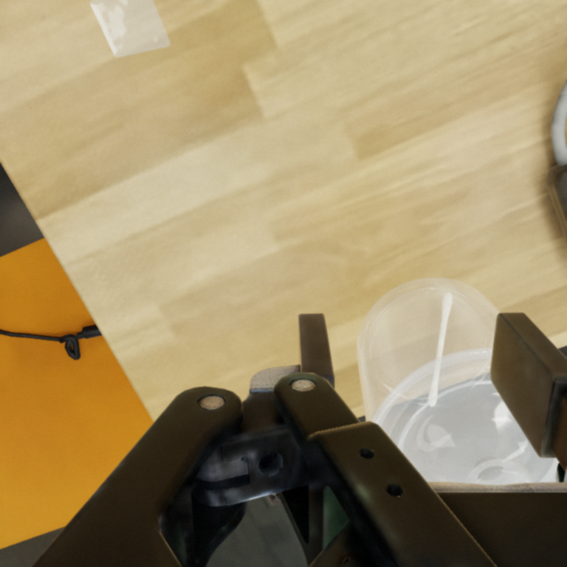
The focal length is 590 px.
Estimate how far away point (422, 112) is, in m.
0.285
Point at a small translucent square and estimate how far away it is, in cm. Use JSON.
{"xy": [138, 32], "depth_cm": 27.1}
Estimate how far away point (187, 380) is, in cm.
34.0
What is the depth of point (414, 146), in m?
0.291
